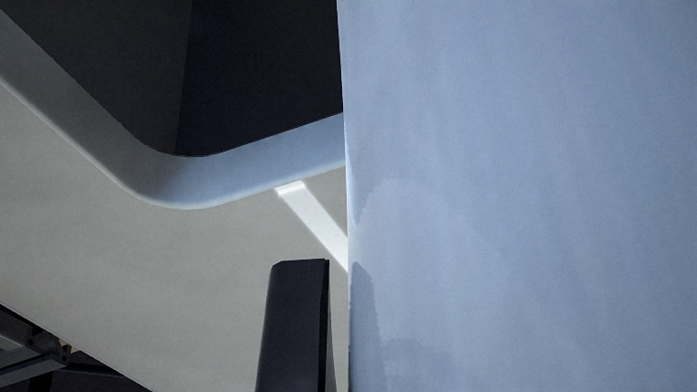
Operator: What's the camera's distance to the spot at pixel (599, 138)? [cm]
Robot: The camera sees the spot at pixel (599, 138) at a depth of 5.6cm.
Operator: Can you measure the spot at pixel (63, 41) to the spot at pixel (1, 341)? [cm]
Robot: A string stretched from the spot at pixel (63, 41) to the spot at pixel (1, 341) would measure 31.3cm.
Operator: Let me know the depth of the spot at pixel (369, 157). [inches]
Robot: The spot at pixel (369, 157) appears at a camera distance of 3.2in.
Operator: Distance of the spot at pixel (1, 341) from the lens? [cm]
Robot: The camera sees the spot at pixel (1, 341) at a depth of 47.9cm.
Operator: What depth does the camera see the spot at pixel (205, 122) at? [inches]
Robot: The distance from the camera to the spot at pixel (205, 122) is 10.7in.
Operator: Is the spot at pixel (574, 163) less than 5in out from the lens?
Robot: Yes.
